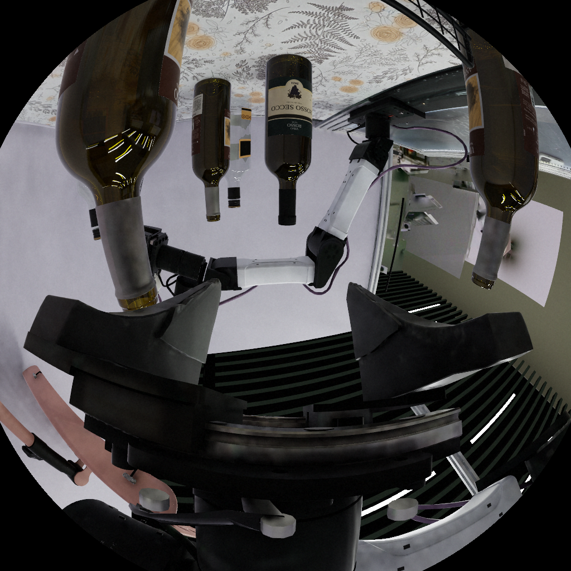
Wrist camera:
Straight-line distance, the olive green wine bottle at (124, 106) to the surface at (345, 309): 1068 mm.
Taking depth into account, the dark wine bottle at (217, 110) and the surface at (68, 217) are 456 mm apart.
Checking the olive green wine bottle at (124, 106) against the dark wine bottle at (217, 110), the one with less depth is the olive green wine bottle.
The surface at (380, 164) and the surface at (185, 102) are 479 mm apart.
In the comparison between the surface at (47, 260) and the surface at (330, 177), the closer to the camera is the surface at (47, 260).
The extra depth of the surface at (68, 217) over the surface at (165, 318) is 258 mm.
Relative to the camera, the surface at (345, 309) sits at a depth of 1037 mm.
